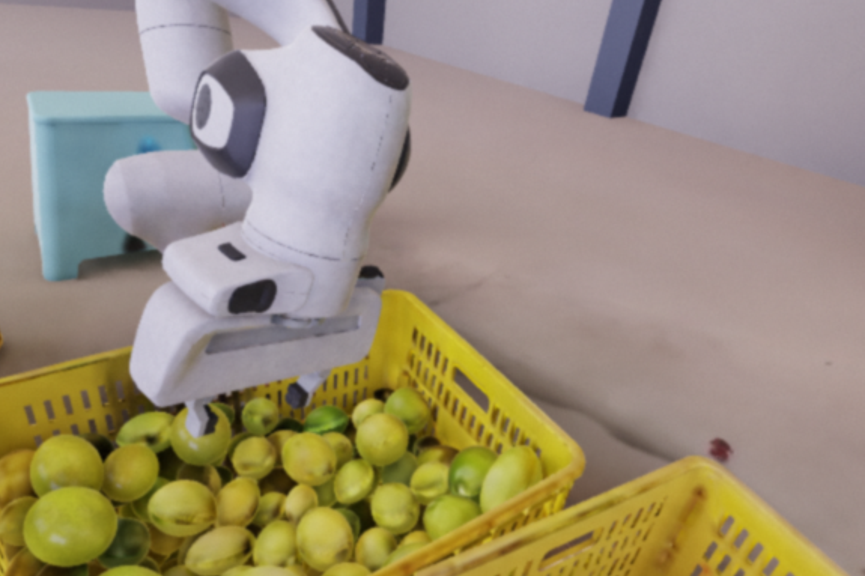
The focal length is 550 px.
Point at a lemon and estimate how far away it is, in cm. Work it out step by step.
Pixel: (318, 551)
Opposite edges: (297, 548), (350, 526)
Size in pixels = sqrt((350 - 297)**2 + (548 - 526)**2) = 57 px
Physical size ~ 5.1 cm
Depth = focal length * physical size / size in pixels = 550 * 5.1 / 57 = 49.2 cm
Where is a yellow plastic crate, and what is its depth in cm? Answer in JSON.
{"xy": [709, 494], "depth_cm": 54.0}
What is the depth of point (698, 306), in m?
1.406
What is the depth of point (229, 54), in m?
0.390
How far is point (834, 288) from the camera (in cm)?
161.8
